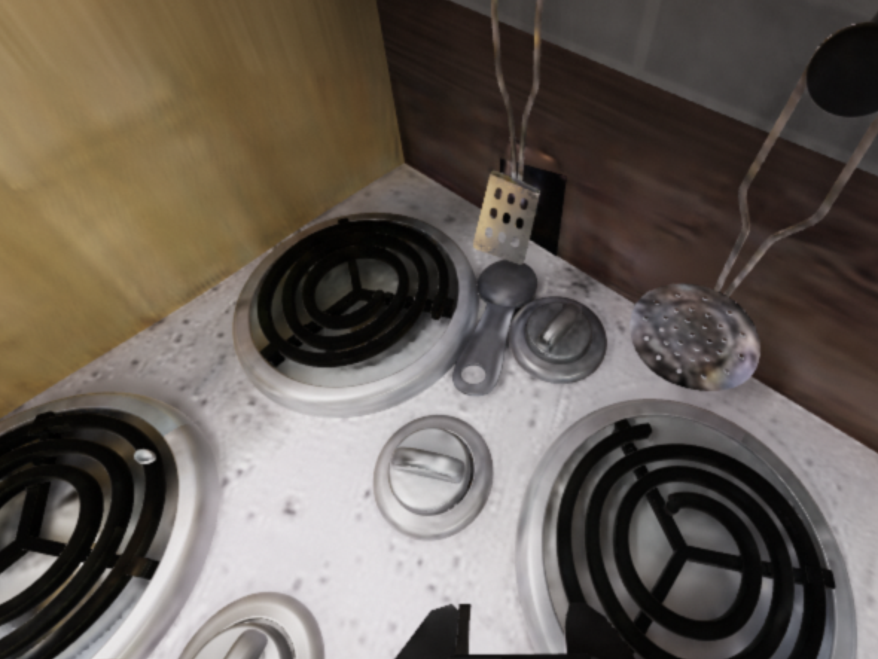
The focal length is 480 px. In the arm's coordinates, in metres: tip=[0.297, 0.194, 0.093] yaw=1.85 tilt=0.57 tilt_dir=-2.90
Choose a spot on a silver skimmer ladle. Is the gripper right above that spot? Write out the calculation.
Silver skimmer ladle: pixel (712, 332)
Going straight down, the gripper lands at: (510, 643)
Offset right in the picture ≈ 0.072 m
Offset up in the picture ≈ 0.089 m
Picture right, in the arm's axes = (cos(yaw), sin(yaw)) = (cos(1.85), sin(1.85)) = (-0.276, 0.961)
Picture up, in the arm's axes = (-sin(yaw), cos(yaw)) = (-0.961, -0.276)
Move = offset right × picture right + offset up × picture up = 0.072 × (-0.276, 0.961) + 0.089 × (-0.961, -0.276) = (-0.105, 0.045) m
New position = tip + move = (0.297, 0.194) + (-0.105, 0.045) = (0.192, 0.239) m
Distance to move = √((-0.105)² + 0.045²) = 0.114 m
Lined up (within 0.02 m)? 0.114 ≥ 0.02, so no
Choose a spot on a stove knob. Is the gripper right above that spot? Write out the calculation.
Stove knob: pixel (561, 332)
Going straight down, the gripper lands at: (510, 643)
Offset right in the picture ≈ 0.026 m
Offset up in the picture ≈ 0.128 m
Picture right, in the arm's axes = (cos(yaw), sin(yaw)) = (cos(1.85), sin(1.85)) = (-0.276, 0.961)
Picture up, in the arm's axes = (-sin(yaw), cos(yaw)) = (-0.961, -0.276)
Move = offset right × picture right + offset up × picture up = 0.026 × (-0.276, 0.961) + 0.128 × (-0.961, -0.276) = (-0.130, -0.010) m
New position = tip + move = (0.297, 0.194) + (-0.130, -0.010) = (0.167, 0.184) m
Distance to move = √((-0.130)² + (-0.010)²) = 0.130 m
Lined up (within 0.02 m)? 0.130 ≥ 0.02, so no
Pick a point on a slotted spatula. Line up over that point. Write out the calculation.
Slotted spatula: pixel (499, 250)
Going straight down, the gripper lands at: (510, 643)
Offset right in the picture ≈ -0.007 m
Offset up in the picture ≈ 0.143 m
Picture right, in the arm's axes = (cos(yaw), sin(yaw)) = (cos(1.85), sin(1.85)) = (-0.276, 0.961)
Picture up, in the arm's axes = (-sin(yaw), cos(yaw)) = (-0.961, -0.276)
Move = offset right × picture right + offset up × picture up = -0.007 × (-0.276, 0.961) + 0.143 × (-0.961, -0.276) = (-0.135, -0.046) m
New position = tip + move = (0.297, 0.194) + (-0.135, -0.046) = (0.162, 0.148) m
Distance to move = √((-0.135)² + (-0.046)²) = 0.143 m
Lined up to begin with (within 0.02 m)? 0.143 ≥ 0.02, so no
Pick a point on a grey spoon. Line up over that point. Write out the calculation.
Grey spoon: pixel (500, 287)
Going straight down, the gripper lands at: (510, 643)
Offset right in the picture ≈ -0.005 m
Offset up in the picture ≈ 0.163 m
Picture right, in the arm's axes = (cos(yaw), sin(yaw)) = (cos(1.85), sin(1.85)) = (-0.276, 0.961)
Picture up, in the arm's axes = (-sin(yaw), cos(yaw)) = (-0.961, -0.276)
Move = offset right × picture right + offset up × picture up = -0.005 × (-0.276, 0.961) + 0.163 × (-0.961, -0.276) = (-0.155, -0.050) m
New position = tip + move = (0.297, 0.194) + (-0.155, -0.050) = (0.142, 0.144) m
Distance to move = √((-0.155)² + (-0.050)²) = 0.163 m
Lined up to begin with (within 0.02 m)? 0.163 ≥ 0.02, so no
